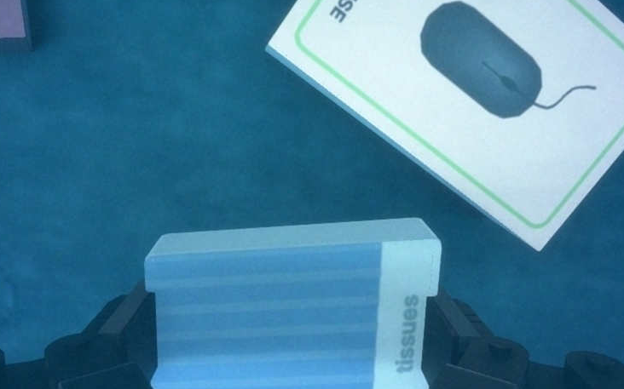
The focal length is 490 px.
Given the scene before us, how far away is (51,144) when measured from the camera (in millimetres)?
212

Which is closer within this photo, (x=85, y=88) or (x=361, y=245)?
(x=361, y=245)

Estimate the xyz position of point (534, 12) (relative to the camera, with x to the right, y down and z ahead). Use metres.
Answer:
(0.078, -0.064, 0.171)

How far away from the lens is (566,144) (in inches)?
7.11

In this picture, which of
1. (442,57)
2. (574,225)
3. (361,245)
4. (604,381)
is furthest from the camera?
(574,225)

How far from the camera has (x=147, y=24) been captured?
0.204 meters

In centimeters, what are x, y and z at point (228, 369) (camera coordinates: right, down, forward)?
(-2.3, 4.9, 13.8)

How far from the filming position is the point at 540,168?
0.182 m

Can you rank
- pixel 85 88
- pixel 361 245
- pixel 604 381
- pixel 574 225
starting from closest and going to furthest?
pixel 604 381
pixel 361 245
pixel 85 88
pixel 574 225

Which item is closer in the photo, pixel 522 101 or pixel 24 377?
pixel 24 377

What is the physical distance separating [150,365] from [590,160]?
0.166 metres

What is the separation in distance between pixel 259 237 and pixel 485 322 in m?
0.147

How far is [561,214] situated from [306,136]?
107 millimetres

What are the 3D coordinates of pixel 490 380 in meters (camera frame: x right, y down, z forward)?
(0.031, 0.032, 0.084)

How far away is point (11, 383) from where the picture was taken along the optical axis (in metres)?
0.097

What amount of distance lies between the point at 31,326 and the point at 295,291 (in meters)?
0.161

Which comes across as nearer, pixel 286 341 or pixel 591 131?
pixel 286 341

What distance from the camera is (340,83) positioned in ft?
0.567

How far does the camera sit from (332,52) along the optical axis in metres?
0.170

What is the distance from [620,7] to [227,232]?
19.5 centimetres

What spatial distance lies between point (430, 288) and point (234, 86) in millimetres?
124

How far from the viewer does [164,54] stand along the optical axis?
206 millimetres

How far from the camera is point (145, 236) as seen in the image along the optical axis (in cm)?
22.2
